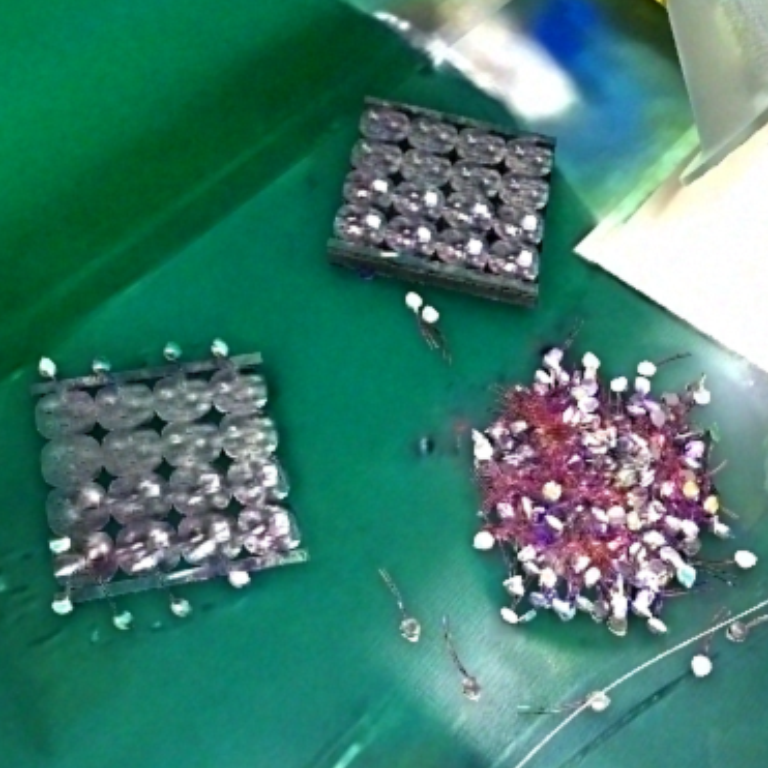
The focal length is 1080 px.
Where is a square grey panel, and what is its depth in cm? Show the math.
Pixel: (75, 545)
Edges: (48, 498), (285, 467)
Apparent size = √((285 − 48)² + (498 − 467)²) = 239 px
Actual size ≈ 10.3 cm
Distance = focal length × actual size / apparent size = 1080 × 10.3 / 239 = 46.5 cm
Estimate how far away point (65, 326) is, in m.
0.514
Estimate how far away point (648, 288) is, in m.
0.558
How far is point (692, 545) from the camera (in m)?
0.482
